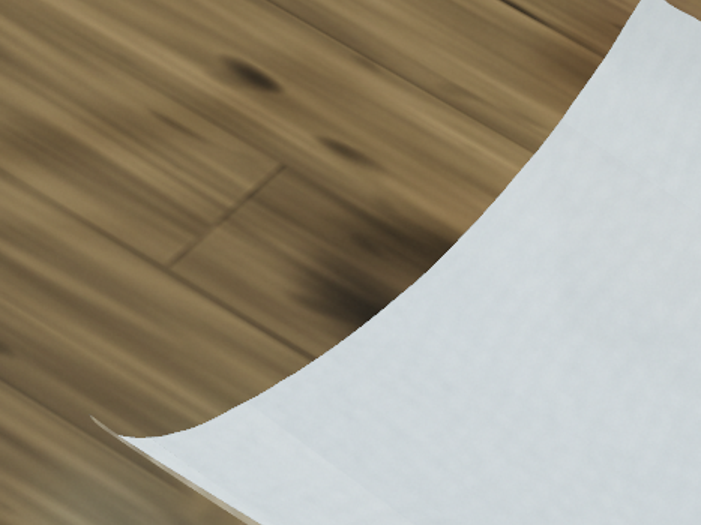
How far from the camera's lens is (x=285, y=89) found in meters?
1.79

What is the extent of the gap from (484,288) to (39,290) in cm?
120.8

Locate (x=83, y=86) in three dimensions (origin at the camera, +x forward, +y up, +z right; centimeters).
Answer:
(172.7, 11.2, -17.0)

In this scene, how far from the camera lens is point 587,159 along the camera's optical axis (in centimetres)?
37.9

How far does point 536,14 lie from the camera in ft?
6.42

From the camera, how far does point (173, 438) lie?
0.32m

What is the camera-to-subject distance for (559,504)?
1.138 ft

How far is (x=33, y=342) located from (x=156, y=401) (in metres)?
0.08

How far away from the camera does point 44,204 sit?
5.328 feet

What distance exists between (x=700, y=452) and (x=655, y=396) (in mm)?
10

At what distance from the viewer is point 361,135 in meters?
1.78

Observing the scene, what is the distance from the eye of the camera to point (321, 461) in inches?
13.26

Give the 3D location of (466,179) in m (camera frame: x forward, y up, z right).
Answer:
(1.774, 0.055, 0.076)

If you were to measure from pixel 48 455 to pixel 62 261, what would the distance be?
16.5 centimetres

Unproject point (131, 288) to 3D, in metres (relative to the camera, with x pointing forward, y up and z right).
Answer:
(1.588, -0.015, -0.129)

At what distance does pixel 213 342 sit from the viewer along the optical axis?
1573 millimetres
